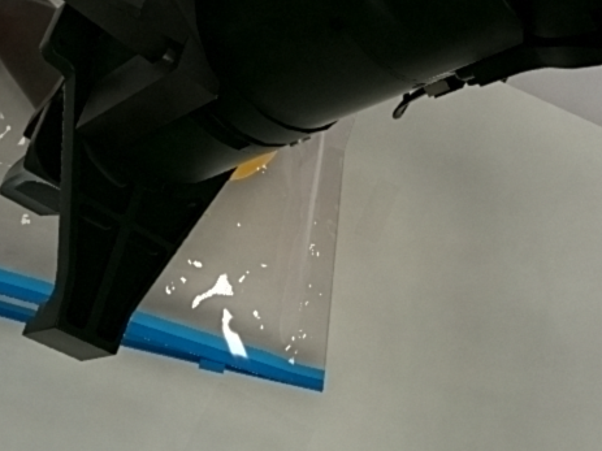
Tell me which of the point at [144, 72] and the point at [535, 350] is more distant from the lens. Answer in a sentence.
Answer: I think the point at [535, 350].
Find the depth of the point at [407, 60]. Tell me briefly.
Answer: Maybe 16.7 cm.
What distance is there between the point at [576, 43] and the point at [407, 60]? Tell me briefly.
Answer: approx 3.5 cm
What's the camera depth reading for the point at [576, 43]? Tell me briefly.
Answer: 14.6 cm or so.
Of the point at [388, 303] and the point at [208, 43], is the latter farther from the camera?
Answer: no
